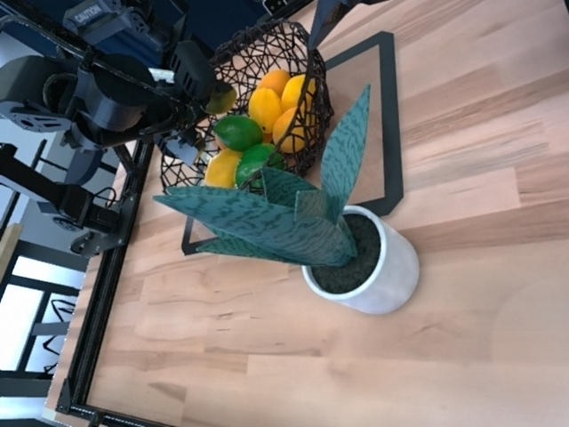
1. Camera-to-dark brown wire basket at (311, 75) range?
about 0.415 m
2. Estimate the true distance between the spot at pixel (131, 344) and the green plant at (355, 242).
about 0.519 m
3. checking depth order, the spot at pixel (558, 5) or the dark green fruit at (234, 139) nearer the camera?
the spot at pixel (558, 5)
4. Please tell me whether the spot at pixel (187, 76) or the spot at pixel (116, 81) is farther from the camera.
the spot at pixel (187, 76)
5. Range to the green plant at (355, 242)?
about 0.340 m
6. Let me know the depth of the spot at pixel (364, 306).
about 0.344 m
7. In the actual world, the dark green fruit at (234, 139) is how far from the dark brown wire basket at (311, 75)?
about 0.147 m
